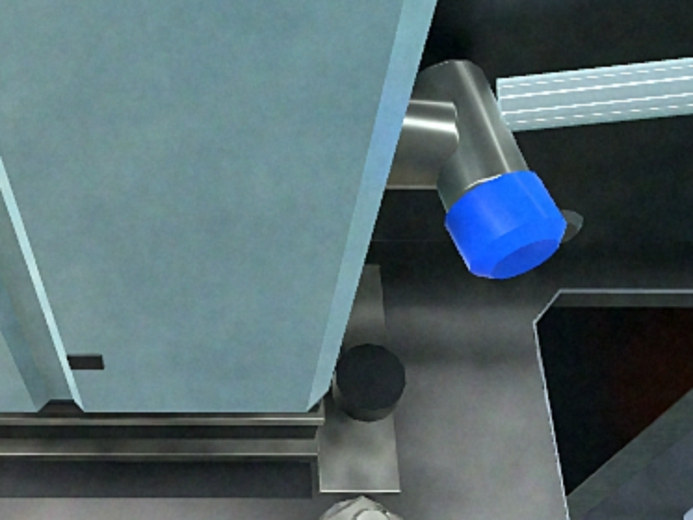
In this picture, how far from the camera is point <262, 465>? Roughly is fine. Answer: 15 cm
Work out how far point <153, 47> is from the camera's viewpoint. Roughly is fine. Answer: 6 cm
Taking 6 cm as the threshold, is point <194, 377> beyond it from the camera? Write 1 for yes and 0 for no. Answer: 1
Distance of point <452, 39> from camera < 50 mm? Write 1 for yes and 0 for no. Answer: 0
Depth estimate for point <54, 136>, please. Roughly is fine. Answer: 7 cm
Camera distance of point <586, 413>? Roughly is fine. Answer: 26 cm
